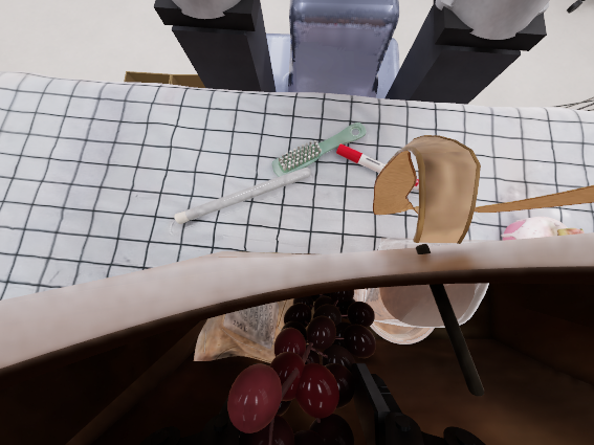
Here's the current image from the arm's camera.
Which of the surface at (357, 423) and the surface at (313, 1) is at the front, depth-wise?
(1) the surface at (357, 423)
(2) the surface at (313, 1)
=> 1
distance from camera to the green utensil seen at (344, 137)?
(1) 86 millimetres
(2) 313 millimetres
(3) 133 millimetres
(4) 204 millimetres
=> 2
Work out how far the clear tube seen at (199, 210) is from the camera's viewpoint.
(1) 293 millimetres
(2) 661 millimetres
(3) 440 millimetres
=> 1
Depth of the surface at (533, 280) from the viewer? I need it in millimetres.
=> 11 millimetres
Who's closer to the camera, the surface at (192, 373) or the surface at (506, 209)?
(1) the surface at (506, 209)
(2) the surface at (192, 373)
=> 1
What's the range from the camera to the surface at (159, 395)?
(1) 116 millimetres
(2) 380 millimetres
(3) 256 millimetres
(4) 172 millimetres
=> 4
